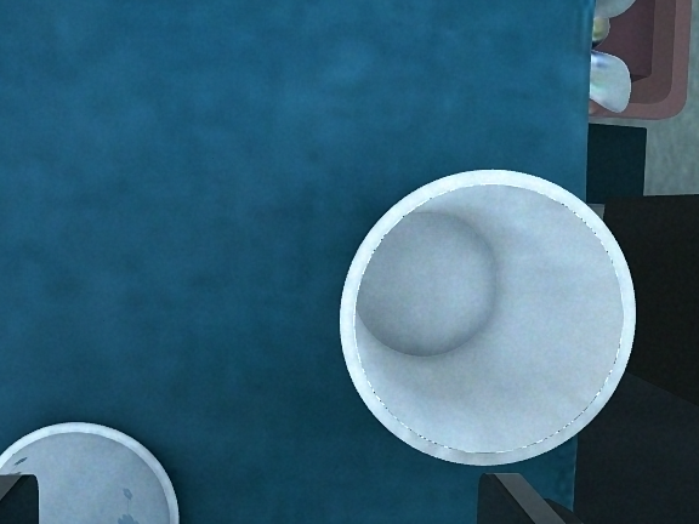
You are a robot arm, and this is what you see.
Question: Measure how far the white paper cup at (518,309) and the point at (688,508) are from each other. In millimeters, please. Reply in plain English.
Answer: Straight-line distance, the white paper cup at (518,309) to the point at (688,508): 794 mm.

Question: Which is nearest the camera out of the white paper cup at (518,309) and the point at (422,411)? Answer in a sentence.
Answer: Comparing the white paper cup at (518,309) with the point at (422,411), the nearer to the camera is the point at (422,411).

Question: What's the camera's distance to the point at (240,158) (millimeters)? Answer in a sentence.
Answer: Along the camera's viewing axis, the point at (240,158) is 250 mm out.

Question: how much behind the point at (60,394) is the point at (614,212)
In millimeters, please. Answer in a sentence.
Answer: Relative to the point at (60,394), the point at (614,212) is further back by 369 mm.

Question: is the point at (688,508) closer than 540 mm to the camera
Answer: No

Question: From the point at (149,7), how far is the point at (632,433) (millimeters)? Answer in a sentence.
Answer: A straight line from the point at (149,7) to the point at (632,433) would be 807 mm long.

